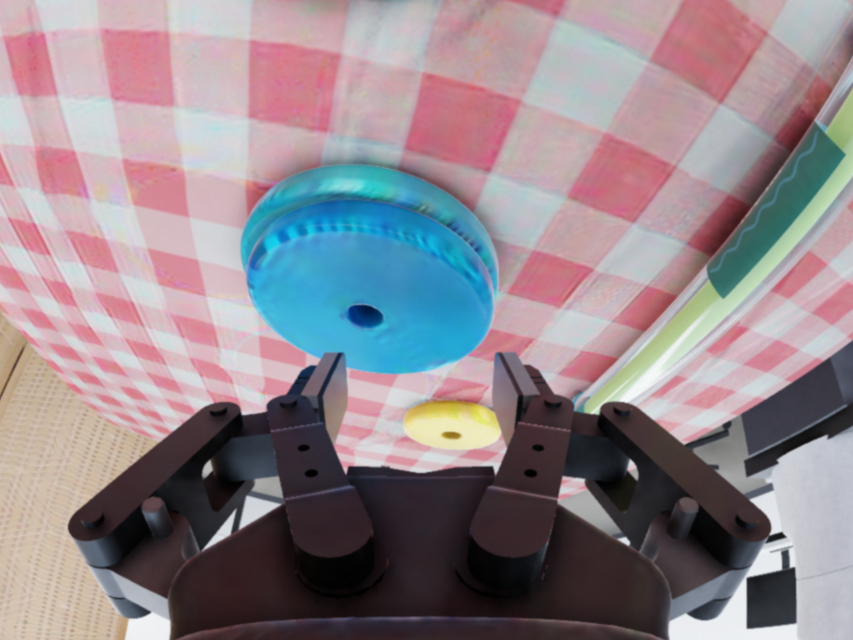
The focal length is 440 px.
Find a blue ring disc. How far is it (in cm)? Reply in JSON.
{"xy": [370, 311], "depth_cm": 19.5}
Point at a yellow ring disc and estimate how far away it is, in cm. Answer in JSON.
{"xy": [442, 426], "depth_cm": 31.9}
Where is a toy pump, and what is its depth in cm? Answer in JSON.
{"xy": [815, 173], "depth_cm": 9.4}
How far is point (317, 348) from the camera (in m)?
0.212
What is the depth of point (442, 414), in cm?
30.4
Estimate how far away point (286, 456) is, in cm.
8.1
